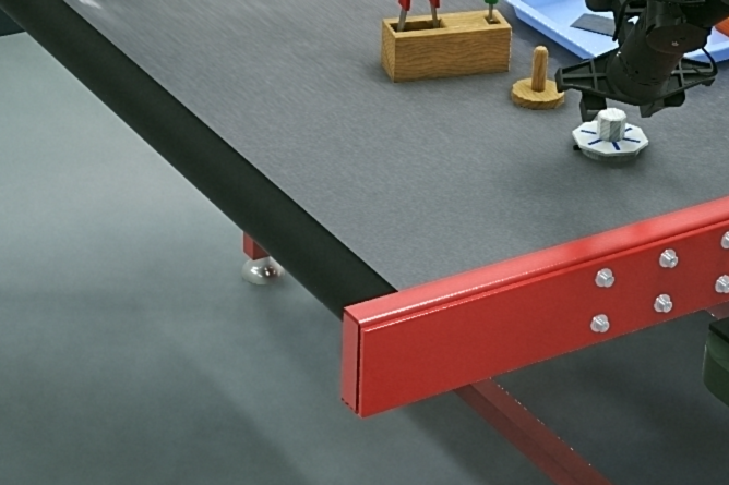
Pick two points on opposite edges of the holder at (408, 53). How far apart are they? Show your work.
Physical size ≈ 14.8 cm
Edges: (380, 51), (510, 40)
Size in the image = √((510 − 380)² + (51 − 40)²) = 130 px
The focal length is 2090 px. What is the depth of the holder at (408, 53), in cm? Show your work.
Depth = focal length × physical size / size in the image = 2090 × 14.8 / 130 = 237.9 cm
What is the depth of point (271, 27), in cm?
246.2
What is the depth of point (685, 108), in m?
2.349
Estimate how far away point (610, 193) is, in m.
2.167
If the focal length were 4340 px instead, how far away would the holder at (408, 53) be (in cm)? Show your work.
Depth = focal length × physical size / size in the image = 4340 × 14.8 / 130 = 494.1 cm
